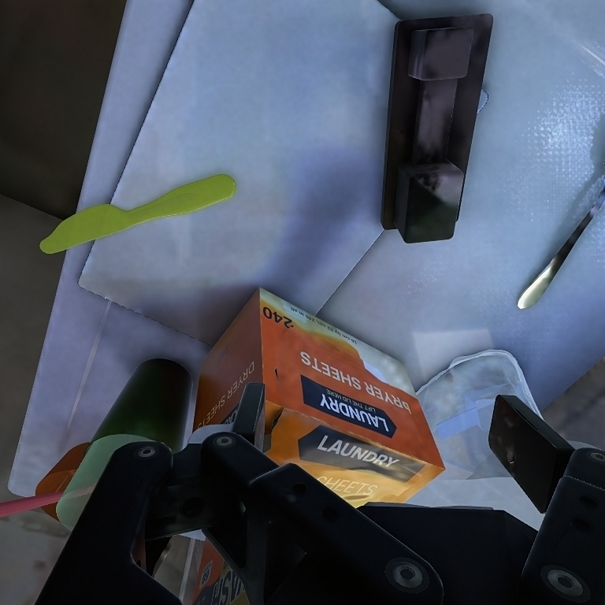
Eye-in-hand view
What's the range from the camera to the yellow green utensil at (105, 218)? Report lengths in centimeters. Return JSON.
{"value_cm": 33.0}
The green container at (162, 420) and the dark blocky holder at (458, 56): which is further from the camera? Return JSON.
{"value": "green container"}
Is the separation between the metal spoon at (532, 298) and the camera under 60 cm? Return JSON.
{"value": true}
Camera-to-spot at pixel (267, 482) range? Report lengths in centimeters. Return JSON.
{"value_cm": 8.9}
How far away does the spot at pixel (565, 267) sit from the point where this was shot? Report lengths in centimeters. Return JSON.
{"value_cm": 37.2}
